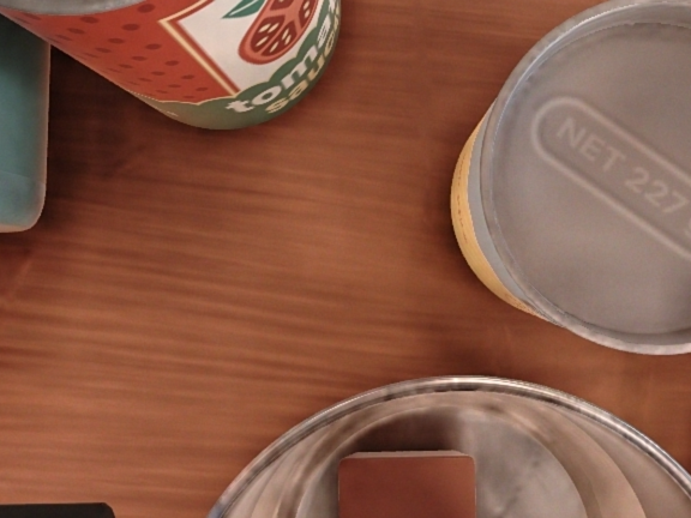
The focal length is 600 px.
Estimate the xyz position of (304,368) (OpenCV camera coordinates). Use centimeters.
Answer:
(-1.1, 3.0, 16.6)

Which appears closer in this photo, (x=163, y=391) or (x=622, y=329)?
(x=622, y=329)

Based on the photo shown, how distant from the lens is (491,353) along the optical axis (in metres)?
0.163

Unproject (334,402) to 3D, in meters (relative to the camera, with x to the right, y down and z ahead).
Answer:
(-0.003, 0.040, 0.166)

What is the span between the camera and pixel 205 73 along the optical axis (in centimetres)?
11.9

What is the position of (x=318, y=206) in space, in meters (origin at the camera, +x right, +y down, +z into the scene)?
(-0.007, -0.014, 0.166)

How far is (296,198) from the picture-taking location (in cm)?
16.6

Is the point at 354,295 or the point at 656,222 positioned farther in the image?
the point at 354,295

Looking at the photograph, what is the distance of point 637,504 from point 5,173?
0.162m

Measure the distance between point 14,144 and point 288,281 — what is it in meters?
0.072

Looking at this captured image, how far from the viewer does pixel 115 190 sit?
170 millimetres

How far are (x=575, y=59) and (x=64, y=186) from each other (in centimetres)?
13.7

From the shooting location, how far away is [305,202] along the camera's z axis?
16.6 centimetres

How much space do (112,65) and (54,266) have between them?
8.0 cm

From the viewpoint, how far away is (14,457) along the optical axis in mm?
172

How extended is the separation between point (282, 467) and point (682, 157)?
0.378 ft

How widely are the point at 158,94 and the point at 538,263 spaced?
0.286ft

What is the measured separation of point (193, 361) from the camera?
16.8cm

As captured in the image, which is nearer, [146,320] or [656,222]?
[656,222]

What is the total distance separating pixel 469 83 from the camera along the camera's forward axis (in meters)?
0.162

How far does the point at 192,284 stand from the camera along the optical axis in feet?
0.552
